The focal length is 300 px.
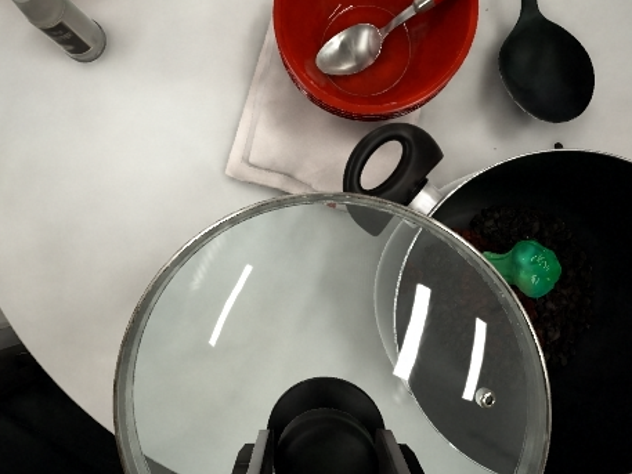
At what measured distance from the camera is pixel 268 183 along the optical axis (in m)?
0.308

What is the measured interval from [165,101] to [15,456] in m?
0.473

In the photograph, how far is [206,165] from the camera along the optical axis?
12.44 inches

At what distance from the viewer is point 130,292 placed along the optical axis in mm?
314

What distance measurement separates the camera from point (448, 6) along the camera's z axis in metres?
0.263

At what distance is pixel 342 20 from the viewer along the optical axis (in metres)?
0.296

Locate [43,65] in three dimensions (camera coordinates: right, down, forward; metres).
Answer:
(-0.288, -0.180, 0.312)

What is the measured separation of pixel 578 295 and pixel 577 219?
0.077 m

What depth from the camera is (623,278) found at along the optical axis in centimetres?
29.3

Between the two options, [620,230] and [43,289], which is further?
[43,289]

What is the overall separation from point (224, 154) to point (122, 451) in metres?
0.258

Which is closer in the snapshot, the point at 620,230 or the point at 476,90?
the point at 620,230

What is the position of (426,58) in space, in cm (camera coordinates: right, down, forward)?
(10.1, -16.5, 28.3)

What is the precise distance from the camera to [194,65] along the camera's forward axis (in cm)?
31.6

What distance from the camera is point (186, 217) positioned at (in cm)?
31.5

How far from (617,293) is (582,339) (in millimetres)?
55
